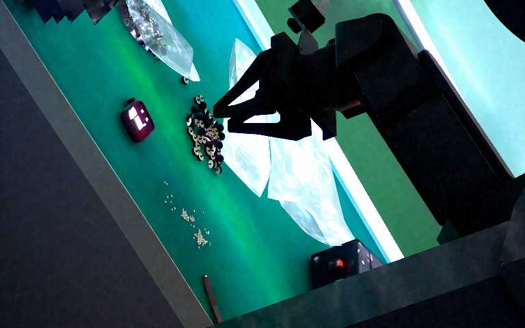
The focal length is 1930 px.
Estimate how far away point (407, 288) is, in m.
1.256
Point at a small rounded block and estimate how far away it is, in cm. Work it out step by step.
Location: (131, 116)
Edges: (128, 105), (146, 138)
Size in pixels = sqrt((146 - 128)^2 + (138 - 105)^2) = 38 px
Actual size ≈ 3.5 cm
Depth = focal length * actual size / size in pixels = 1930 * 3.5 / 38 = 177.8 cm
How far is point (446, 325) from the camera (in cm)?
123.4
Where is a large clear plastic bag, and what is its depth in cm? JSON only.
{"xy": [318, 218], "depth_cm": 196.8}
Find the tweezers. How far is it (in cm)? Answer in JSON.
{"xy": [205, 280], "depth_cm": 180.6}
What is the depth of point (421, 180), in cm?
173.8
